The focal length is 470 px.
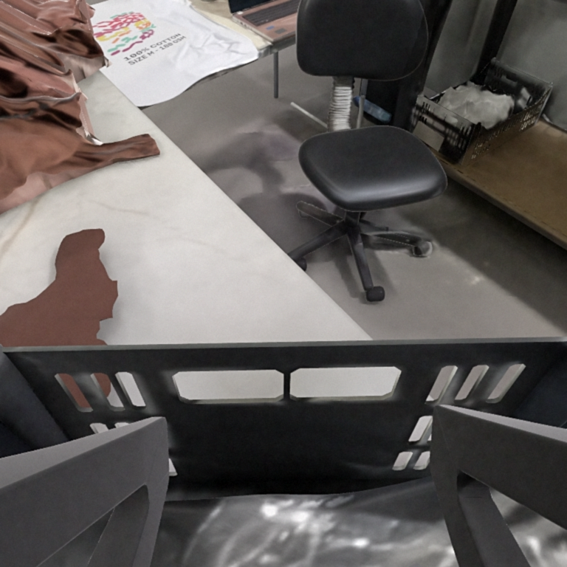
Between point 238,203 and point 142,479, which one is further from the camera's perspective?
point 238,203

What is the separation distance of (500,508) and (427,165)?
4.423ft

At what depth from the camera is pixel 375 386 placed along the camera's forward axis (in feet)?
1.25

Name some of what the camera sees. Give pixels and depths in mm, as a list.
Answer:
- black chair (363, 41): 1447 mm

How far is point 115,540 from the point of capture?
0.08m

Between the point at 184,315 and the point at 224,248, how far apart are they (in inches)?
3.46

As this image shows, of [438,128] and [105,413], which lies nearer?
[105,413]

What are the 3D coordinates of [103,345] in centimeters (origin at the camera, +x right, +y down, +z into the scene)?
(-7.7, 2.7, 20.4)

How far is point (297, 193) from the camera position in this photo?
1.92 m

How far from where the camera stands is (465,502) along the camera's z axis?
8.1 centimetres

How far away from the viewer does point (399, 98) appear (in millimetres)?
1810

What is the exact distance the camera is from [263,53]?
4.698ft

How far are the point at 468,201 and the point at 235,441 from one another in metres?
1.84

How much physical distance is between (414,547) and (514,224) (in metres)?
1.82

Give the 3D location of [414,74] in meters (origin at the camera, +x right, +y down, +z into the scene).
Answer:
(0.477, -0.759, 1.727)

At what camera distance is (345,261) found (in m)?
1.68

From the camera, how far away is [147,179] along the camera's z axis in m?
0.55

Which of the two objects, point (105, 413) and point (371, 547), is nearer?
point (371, 547)
